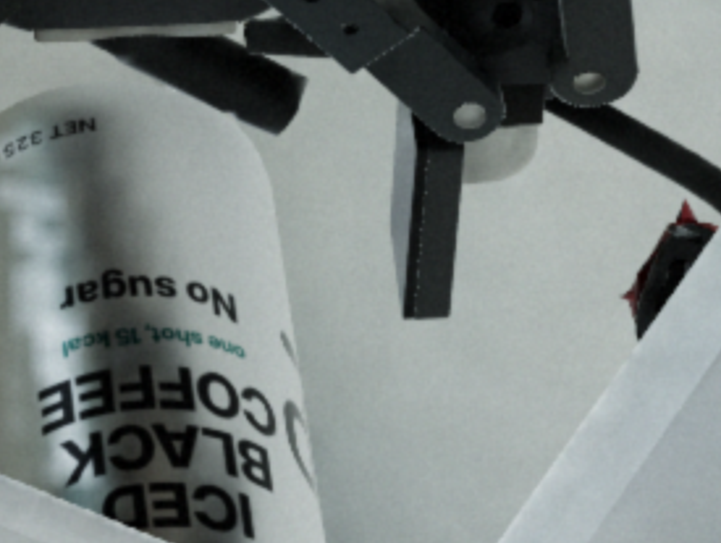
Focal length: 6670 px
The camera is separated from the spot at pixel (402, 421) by 1.109 metres.
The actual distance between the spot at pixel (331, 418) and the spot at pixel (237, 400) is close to 0.073 metres.
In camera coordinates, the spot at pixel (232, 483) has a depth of 1.024 metres.
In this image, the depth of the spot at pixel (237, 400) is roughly 1.039 metres.
